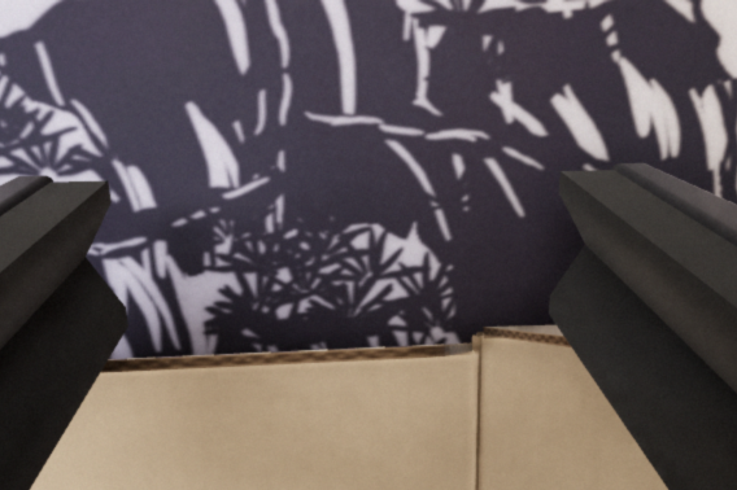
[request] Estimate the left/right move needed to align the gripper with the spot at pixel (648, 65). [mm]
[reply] right 54
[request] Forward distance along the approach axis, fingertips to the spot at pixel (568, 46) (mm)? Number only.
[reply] 24
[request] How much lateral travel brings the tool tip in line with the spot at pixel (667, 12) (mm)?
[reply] right 57
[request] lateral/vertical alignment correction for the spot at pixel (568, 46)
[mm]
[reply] right 40, then up 26
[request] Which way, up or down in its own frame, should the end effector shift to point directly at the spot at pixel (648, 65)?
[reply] up
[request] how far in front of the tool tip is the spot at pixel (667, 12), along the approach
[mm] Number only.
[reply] 24
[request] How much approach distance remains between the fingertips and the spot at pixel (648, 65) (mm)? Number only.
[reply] 24
